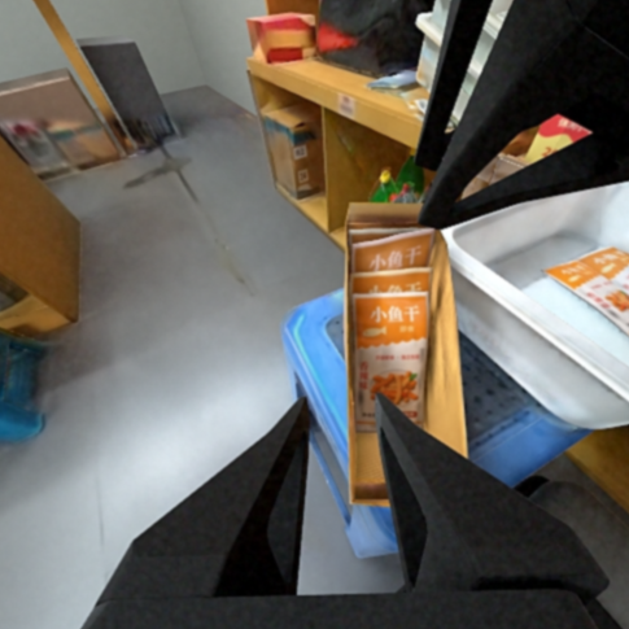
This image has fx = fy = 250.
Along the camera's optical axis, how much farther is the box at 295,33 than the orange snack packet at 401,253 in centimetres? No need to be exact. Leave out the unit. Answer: 85
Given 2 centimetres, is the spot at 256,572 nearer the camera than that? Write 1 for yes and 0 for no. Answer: 0
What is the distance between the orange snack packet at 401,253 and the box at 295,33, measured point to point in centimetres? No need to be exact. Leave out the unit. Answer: 125
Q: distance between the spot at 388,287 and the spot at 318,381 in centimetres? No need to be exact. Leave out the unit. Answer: 12
